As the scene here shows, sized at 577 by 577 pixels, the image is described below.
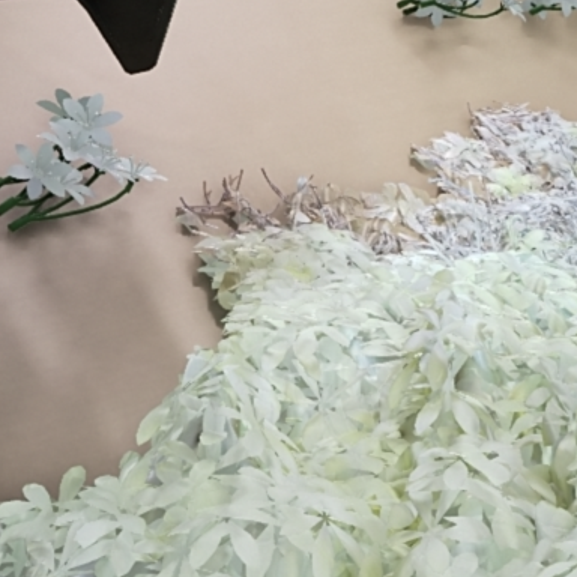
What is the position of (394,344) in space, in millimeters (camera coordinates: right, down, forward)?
(37, 20, 442)

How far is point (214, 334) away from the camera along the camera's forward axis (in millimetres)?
505

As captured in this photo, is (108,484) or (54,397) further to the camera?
(54,397)

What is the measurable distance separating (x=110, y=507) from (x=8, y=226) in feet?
0.560

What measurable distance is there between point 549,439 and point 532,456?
1.7cm

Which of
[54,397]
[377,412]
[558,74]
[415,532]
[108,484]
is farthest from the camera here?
[558,74]

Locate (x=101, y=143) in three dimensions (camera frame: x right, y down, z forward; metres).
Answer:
(-0.076, -0.059, 0.526)

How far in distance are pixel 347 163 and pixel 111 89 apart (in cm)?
11.6

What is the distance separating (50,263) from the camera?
50.9 cm

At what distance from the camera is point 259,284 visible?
0.488m

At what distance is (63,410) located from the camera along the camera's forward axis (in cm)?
45.8

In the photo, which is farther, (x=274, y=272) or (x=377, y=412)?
(x=274, y=272)

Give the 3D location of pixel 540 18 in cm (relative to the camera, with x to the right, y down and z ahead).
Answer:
(14.9, -16.0, 76.5)

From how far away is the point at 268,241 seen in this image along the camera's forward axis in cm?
53.1

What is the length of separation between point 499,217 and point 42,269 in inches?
8.17

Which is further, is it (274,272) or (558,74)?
(558,74)

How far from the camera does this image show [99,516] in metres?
0.389

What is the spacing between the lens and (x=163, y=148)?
581 mm

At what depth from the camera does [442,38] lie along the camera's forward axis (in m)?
0.717

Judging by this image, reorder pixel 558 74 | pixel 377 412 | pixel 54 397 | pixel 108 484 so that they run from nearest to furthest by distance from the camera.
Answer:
pixel 108 484
pixel 377 412
pixel 54 397
pixel 558 74

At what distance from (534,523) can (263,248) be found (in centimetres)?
18.3

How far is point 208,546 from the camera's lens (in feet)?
1.161

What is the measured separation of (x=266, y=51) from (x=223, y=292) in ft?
0.672
